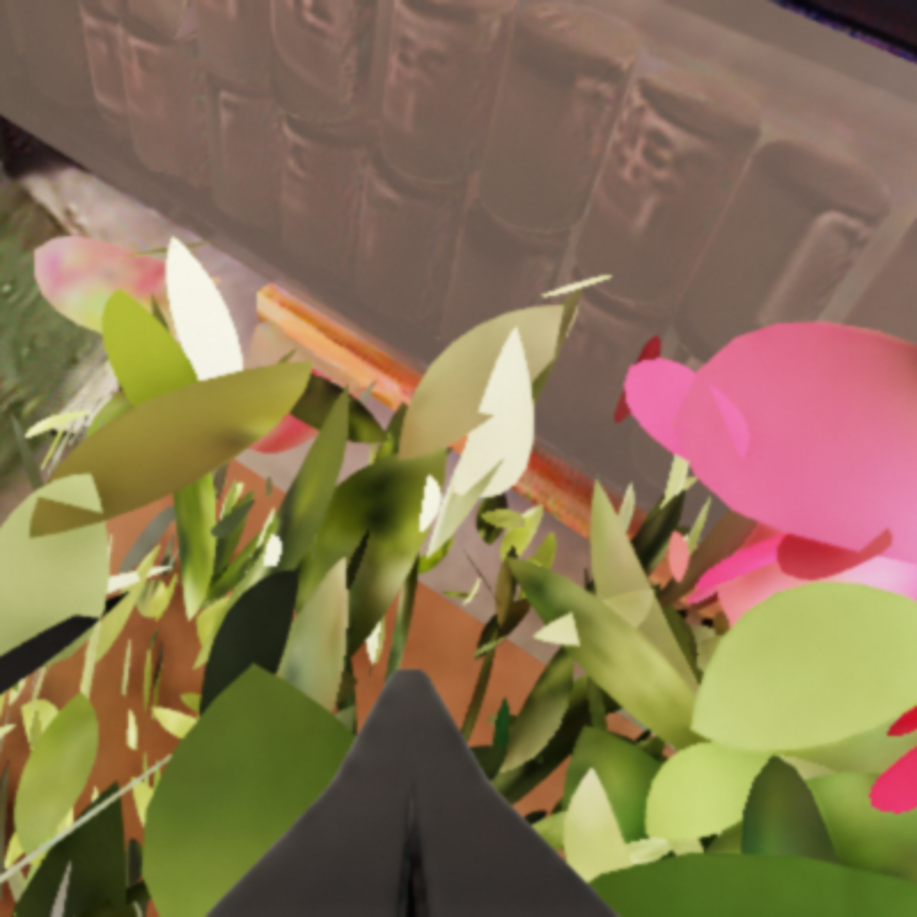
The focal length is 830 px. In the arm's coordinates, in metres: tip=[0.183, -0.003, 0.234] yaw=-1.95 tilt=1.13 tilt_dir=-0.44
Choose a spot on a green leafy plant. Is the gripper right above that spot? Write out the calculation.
Green leafy plant: pixel (798, 798)
Spot straight below the gripper: (344, 904)
Error right in the image ≈ 0.064 m
Error up in the image ≈ -0.005 m, ignoring height (the point only appears above the landing spot because of the viewpoint)
Image right, in the arm's axes = (cos(yaw), sin(yaw)) = (cos(-1.95), sin(-1.95)) = (-0.370, -0.929)
Image up, in the arm's axes = (-sin(yaw), cos(yaw)) = (0.929, -0.370)
Move = error right · image right + error up · image up = 0.064 · (-0.370, -0.929) + (-0.005) · (0.929, -0.370) = (-0.028, -0.058) m
Target = tip + move = (0.183, -0.003) + (-0.028, -0.058) = (0.155, -0.061) m
Length of the move = √((-0.028)² + (-0.058)²) = 0.064 m
Lined up (within 0.02 m)? 0.064 ≥ 0.02, so no
